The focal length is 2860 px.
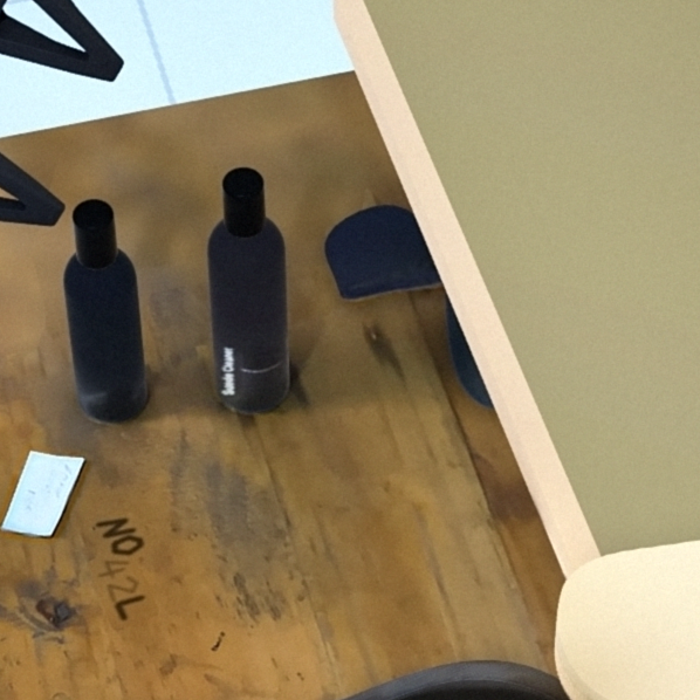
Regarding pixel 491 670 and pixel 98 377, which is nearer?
pixel 491 670

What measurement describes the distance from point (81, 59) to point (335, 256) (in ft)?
1.07

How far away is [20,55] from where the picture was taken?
1.29 metres

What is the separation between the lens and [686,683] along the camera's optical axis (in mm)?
1074

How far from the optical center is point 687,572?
110.7 centimetres

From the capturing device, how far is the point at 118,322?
1454 millimetres

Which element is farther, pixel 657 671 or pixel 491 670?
pixel 491 670

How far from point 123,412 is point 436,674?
235 millimetres

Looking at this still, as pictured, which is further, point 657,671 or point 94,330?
point 94,330

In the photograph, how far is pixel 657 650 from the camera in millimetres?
1083

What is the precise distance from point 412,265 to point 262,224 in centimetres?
17.1

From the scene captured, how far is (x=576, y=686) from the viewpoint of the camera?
3.555ft

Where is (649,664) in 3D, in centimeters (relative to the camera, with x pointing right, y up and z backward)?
(11.3, -11.8, -107.9)

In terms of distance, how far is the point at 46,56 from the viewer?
1.29 meters

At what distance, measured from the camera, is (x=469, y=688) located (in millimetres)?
1394

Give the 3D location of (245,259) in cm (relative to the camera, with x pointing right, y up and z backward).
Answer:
(-5.2, 4.5, -142.8)
